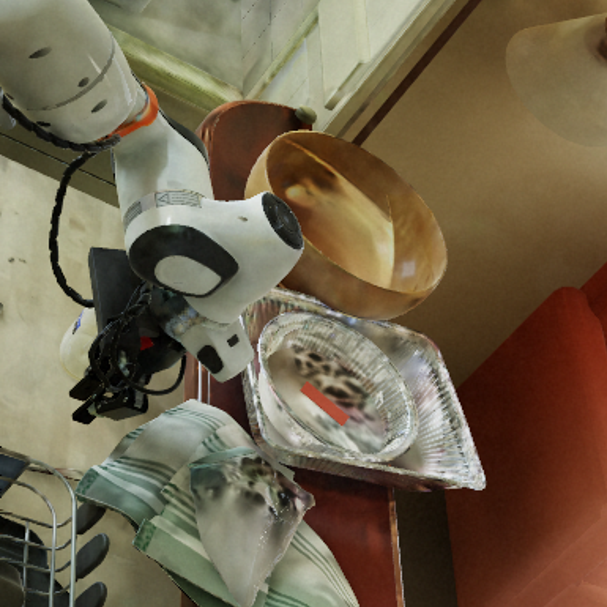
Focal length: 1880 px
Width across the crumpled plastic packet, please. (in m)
0.13
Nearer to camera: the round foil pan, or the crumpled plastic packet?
crumpled plastic packet
